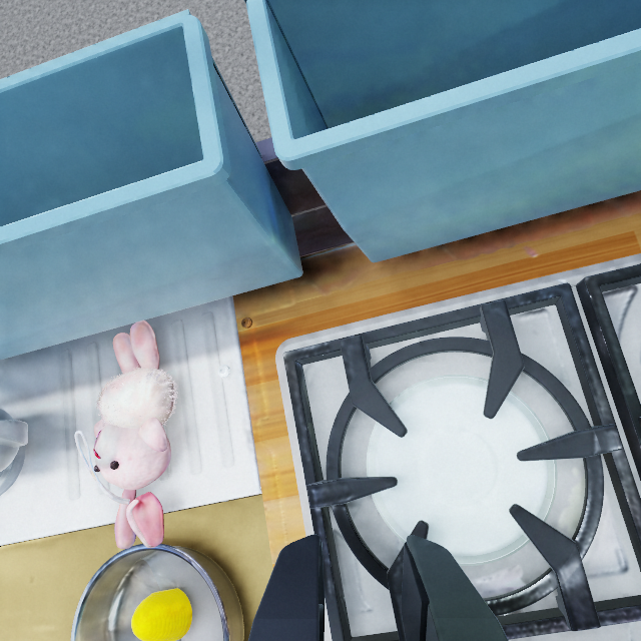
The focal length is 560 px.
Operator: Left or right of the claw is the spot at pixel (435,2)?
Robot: Easy: right.
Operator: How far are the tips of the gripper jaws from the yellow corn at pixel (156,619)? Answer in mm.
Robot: The yellow corn at pixel (156,619) is 237 mm away.
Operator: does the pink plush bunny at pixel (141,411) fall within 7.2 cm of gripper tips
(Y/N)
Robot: N.
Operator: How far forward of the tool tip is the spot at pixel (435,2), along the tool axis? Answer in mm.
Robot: About 34 mm.
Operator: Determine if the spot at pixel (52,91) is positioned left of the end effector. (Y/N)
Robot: Y.
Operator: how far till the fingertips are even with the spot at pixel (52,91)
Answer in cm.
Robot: The spot at pixel (52,91) is 3.3 cm ahead.
